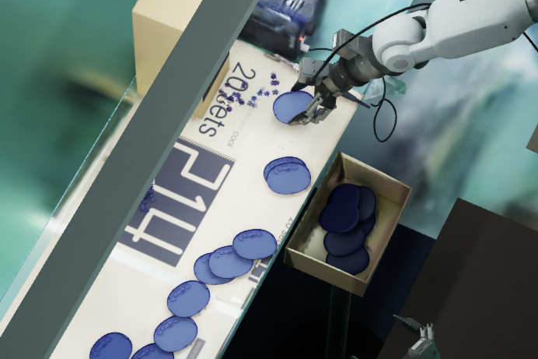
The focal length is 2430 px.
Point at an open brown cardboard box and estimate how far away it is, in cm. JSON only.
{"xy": [392, 195], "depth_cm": 454.5}
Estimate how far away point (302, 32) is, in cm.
453.3
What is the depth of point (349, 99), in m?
4.531
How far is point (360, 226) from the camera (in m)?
4.516
